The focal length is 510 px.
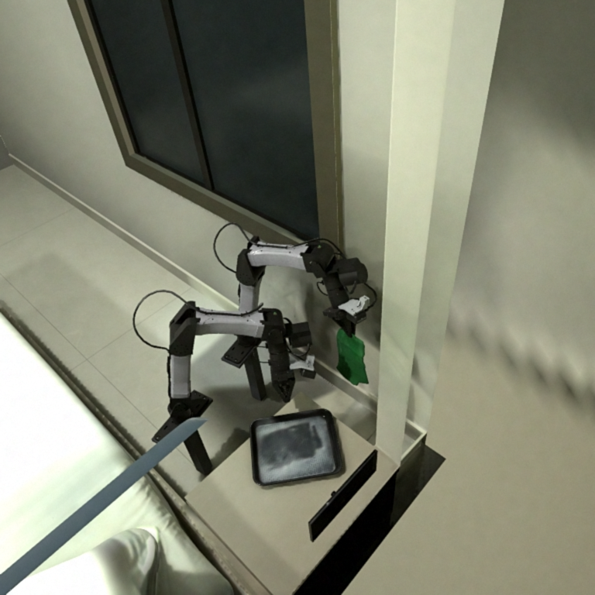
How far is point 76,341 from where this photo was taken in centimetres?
237.0

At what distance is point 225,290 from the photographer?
2.33 metres

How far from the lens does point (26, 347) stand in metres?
1.60

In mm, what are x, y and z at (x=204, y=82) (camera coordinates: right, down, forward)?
(-290, -674, 1590)

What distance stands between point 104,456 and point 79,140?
1852mm

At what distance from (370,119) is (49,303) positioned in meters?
2.04

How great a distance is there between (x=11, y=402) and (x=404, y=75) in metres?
1.35

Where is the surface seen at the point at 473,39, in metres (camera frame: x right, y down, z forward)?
(0.319, -0.468, 0.919)

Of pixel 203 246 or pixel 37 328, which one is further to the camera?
pixel 37 328

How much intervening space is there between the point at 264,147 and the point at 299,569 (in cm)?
117.4

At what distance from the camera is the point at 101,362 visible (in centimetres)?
226.5

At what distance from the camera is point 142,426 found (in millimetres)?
2005

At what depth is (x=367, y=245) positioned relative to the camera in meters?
1.45

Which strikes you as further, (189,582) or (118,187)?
(118,187)

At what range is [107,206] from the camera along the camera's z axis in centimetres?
282.2

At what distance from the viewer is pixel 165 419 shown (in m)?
2.02

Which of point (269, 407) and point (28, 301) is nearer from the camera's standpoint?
point (269, 407)
